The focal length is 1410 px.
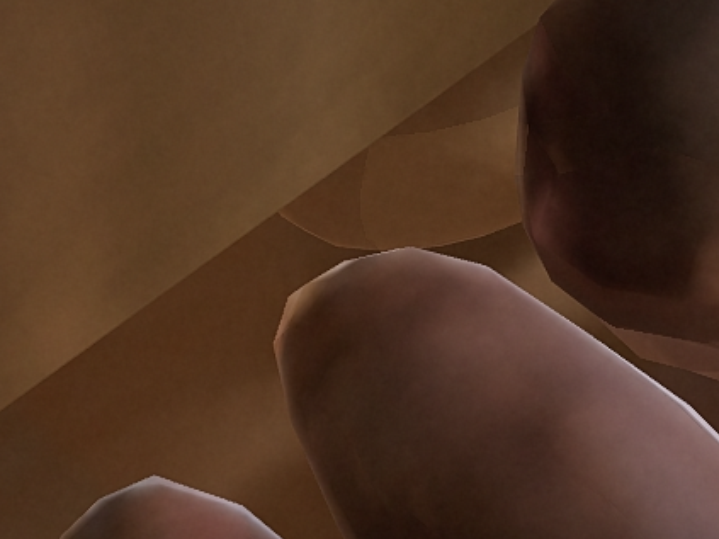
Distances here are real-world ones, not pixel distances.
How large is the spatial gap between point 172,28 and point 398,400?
6.9 cm

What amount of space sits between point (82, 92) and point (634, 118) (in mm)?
92

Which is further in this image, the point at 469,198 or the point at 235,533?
the point at 469,198

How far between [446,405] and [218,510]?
0.134ft

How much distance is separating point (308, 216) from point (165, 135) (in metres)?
0.095

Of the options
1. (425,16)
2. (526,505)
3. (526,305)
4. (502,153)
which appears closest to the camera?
(526,505)

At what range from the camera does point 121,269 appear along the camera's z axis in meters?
0.239

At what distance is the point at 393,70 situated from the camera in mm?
268

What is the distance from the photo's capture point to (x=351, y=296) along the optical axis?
246 mm

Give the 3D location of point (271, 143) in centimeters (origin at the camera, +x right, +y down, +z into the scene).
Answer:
(-1.6, -2.2, 25.2)

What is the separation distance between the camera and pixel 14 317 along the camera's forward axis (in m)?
0.226

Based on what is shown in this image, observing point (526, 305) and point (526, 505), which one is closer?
point (526, 505)

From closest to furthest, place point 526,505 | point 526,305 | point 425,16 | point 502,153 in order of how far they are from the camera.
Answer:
point 526,505
point 526,305
point 425,16
point 502,153

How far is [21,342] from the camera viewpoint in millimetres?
229

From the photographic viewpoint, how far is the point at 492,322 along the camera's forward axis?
0.750 feet

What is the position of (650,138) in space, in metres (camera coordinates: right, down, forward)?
(0.049, -0.022, 0.239)

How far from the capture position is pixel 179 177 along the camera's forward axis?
239mm

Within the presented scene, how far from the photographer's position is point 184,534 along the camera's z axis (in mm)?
213

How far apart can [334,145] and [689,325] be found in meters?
0.073

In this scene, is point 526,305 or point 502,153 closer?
point 526,305

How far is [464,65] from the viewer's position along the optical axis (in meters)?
0.283

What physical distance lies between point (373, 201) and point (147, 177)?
0.093 m

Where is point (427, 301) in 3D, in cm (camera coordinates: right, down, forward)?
(1.1, 0.5, 23.6)
